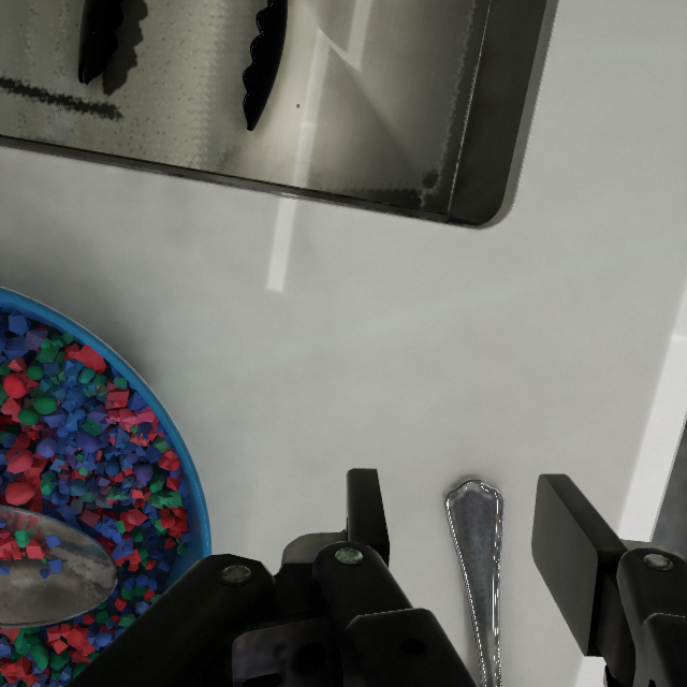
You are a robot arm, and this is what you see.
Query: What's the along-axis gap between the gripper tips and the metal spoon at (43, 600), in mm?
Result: 72 mm.
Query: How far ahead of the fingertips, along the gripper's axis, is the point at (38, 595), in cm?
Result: 7.4 cm.
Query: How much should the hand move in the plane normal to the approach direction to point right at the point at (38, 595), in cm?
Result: 13.2 cm to the left and 6.8 cm down.
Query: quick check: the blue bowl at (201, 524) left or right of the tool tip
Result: Left.
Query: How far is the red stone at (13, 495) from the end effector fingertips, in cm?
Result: 15.3 cm.
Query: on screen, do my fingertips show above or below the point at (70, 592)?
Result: Above.
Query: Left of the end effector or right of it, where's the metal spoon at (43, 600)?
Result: Left.
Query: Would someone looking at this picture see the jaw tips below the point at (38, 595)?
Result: No.
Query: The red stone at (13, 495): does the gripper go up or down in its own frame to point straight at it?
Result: Down.
